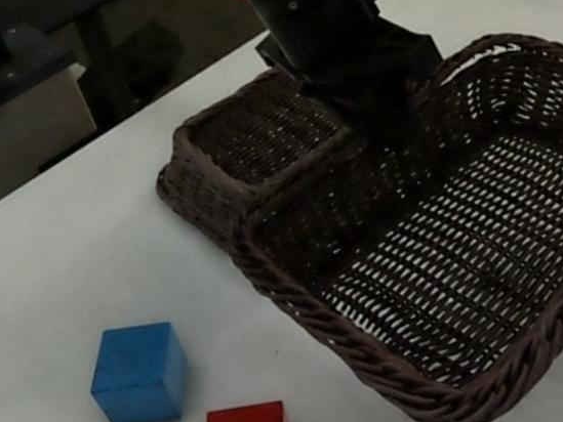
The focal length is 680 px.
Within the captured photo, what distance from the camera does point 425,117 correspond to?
1.599ft

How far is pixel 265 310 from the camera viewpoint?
563 mm

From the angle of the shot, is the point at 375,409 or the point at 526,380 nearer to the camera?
the point at 526,380

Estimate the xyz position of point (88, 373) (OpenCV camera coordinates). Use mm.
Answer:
(-146, 123, 553)

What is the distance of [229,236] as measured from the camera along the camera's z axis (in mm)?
414

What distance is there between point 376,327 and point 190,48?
2018mm

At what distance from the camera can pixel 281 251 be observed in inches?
16.95

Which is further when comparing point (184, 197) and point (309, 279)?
point (184, 197)

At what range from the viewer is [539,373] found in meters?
0.32

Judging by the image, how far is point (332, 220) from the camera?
18.19 inches

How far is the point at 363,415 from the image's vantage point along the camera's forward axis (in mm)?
487

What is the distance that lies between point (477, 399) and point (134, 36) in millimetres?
1207

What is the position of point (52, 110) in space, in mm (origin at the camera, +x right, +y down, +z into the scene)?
(-358, -161, 1102)

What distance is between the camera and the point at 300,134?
61.6 centimetres

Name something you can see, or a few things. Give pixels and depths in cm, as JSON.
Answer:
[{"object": "blue cube", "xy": [133, 368], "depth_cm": 48.7}]

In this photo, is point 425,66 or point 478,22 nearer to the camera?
point 425,66

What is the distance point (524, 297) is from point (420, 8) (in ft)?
1.75

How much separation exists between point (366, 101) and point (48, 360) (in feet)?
1.09
